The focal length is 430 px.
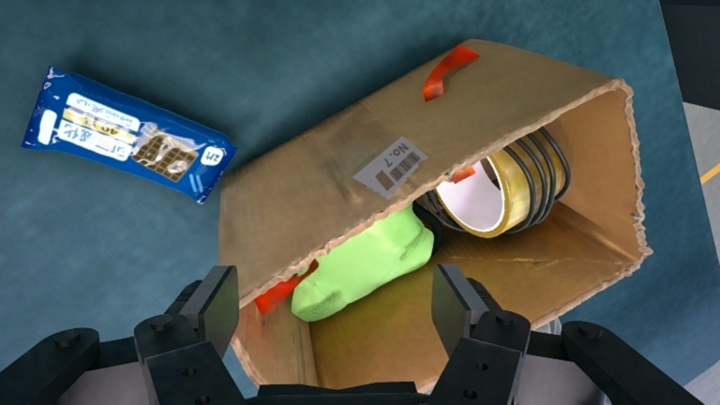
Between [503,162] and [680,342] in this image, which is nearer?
[503,162]

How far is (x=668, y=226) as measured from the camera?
1.666 feet

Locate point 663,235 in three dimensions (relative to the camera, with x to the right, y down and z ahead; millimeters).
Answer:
(358, 39, 512)

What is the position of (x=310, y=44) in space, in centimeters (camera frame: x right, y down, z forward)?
(-3.6, -11.5, 31.5)

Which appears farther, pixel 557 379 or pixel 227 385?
pixel 557 379

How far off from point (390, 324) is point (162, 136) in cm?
20.4

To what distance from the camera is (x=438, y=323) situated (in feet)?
0.478

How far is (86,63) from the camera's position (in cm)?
28.2

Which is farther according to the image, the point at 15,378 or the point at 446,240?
the point at 446,240

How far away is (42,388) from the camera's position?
0.081m

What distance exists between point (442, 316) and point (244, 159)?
239 millimetres

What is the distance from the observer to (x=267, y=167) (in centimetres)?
31.5

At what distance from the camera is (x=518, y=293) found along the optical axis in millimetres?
296

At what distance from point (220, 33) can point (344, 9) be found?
0.290 feet

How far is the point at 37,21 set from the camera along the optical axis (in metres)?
0.266

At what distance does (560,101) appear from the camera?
0.706ft

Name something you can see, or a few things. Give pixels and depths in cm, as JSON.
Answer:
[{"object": "coiled black cable", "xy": [540, 217], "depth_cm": 29.8}, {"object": "blue snack packet", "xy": [68, 117], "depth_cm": 26.7}]

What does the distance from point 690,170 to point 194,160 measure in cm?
51.1
